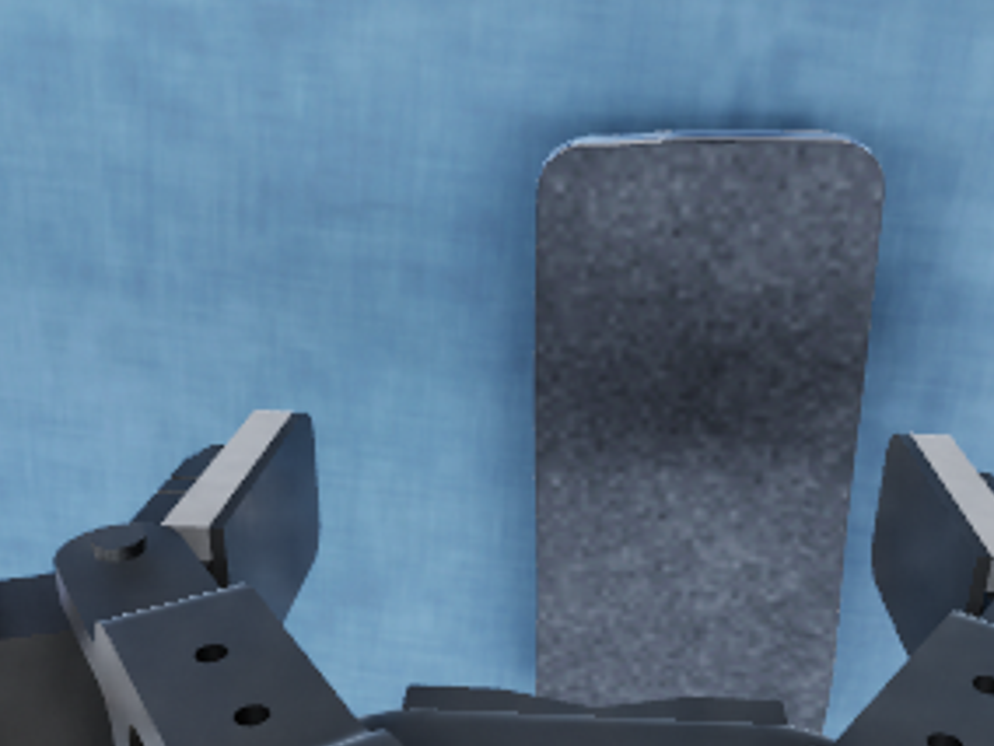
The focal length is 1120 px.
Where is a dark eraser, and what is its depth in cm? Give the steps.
Pixel: (712, 488)
Endpoints: (535, 402), (856, 436)
Size in the image = sqrt((856 - 535)^2 + (436 - 402)^2) = 323 px
Actual size ≈ 5.3 cm
Depth = focal length * actual size / size in the image = 1120 * 5.3 / 323 = 18.4 cm
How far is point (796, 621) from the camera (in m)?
0.196
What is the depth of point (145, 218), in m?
0.206
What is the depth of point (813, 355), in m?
0.179
